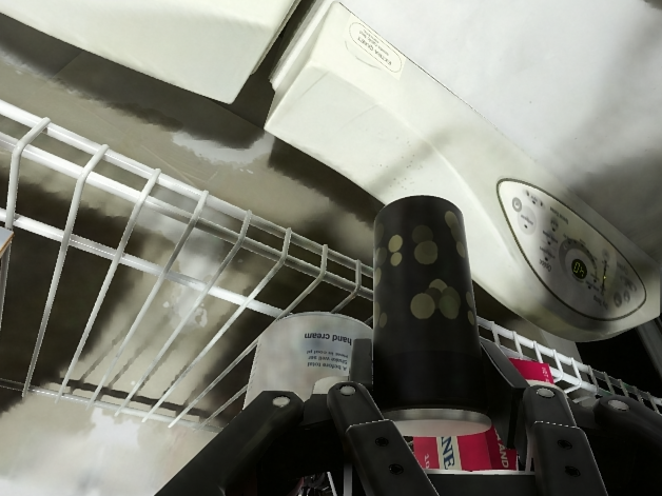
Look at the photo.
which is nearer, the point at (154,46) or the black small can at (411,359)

the black small can at (411,359)

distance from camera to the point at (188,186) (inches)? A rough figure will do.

9 inches

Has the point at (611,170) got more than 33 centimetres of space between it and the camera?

yes

